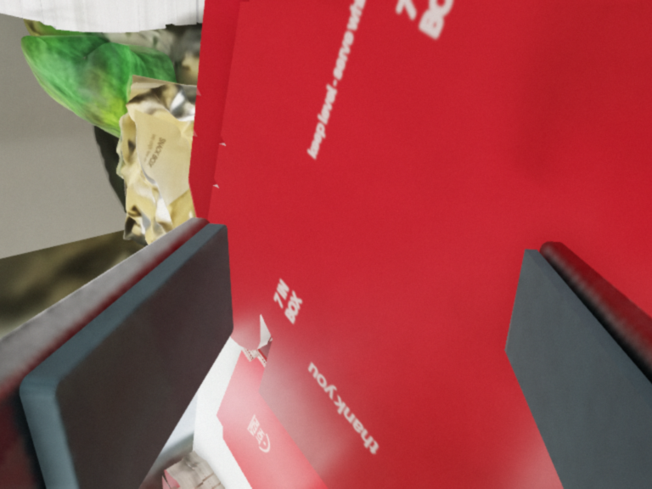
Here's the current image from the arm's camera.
Of the spot at pixel [317, 270] and the spot at pixel [617, 102], the lower depth value goes to the spot at pixel [617, 102].
The camera's distance to the spot at pixel [49, 20] comes out to 671 millimeters.
Seen from the camera, the spot at pixel [239, 25] lies at a depth of 159 millimeters.
The Euclidean distance from the spot at pixel [193, 93] to the spot at pixel [49, 20] measures 239 millimeters.
The camera sees the spot at pixel [362, 54] at a depth of 122 millimeters.
The distance between the lens and the spot at pixel [272, 166] is 168 millimeters.
The distance between the lens and the spot at pixel [193, 93] is 652 millimeters.
From the spot at pixel [239, 25] to the spot at pixel [272, 166] it is 50 millimeters.
